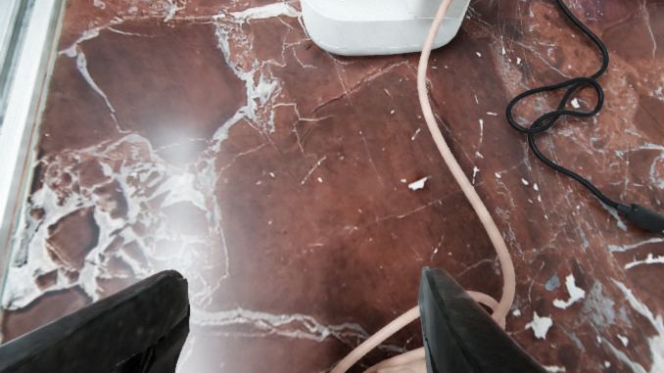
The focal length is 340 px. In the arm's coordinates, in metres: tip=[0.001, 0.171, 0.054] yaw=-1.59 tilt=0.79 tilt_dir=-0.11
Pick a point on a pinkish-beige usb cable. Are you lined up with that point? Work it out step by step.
Pinkish-beige usb cable: pixel (398, 371)
Going straight down, the gripper lands at: (322, 297)
Gap right in the image ≈ 0.032 m
Gap up in the image ≈ -0.026 m
Image right, in the arm's axes = (cos(yaw), sin(yaw)) = (cos(-1.59), sin(-1.59)) = (-0.019, -1.000)
Image up, in the arm's axes = (-sin(yaw), cos(yaw)) = (1.000, -0.019)
Move = gap right × image right + gap up × image up = 0.032 × (-0.019, -1.000) + (-0.026) × (1.000, -0.019) = (-0.027, -0.032) m
New position = tip + move = (0.001, 0.171) + (-0.027, -0.032) = (-0.026, 0.139) m
Length of the move = √((-0.027)² + (-0.032)²) = 0.042 m
Lined up (within 0.02 m)? 0.042 ≥ 0.02, so no
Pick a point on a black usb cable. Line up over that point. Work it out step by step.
Black usb cable: pixel (657, 220)
Going straight down, the gripper lands at: (322, 297)
Gap right in the image ≈ 0.162 m
Gap up in the image ≈ 0.035 m
Image right, in the arm's axes = (cos(yaw), sin(yaw)) = (cos(-1.59), sin(-1.59)) = (-0.019, -1.000)
Image up, in the arm's axes = (-sin(yaw), cos(yaw)) = (1.000, -0.019)
Move = gap right × image right + gap up × image up = 0.162 × (-0.019, -1.000) + 0.035 × (1.000, -0.019) = (0.032, -0.163) m
New position = tip + move = (0.001, 0.171) + (0.032, -0.163) = (0.033, 0.008) m
Length of the move = √(0.032² + (-0.163)²) = 0.166 m
Lined up to begin with (within 0.02 m)? 0.166 ≥ 0.02, so no
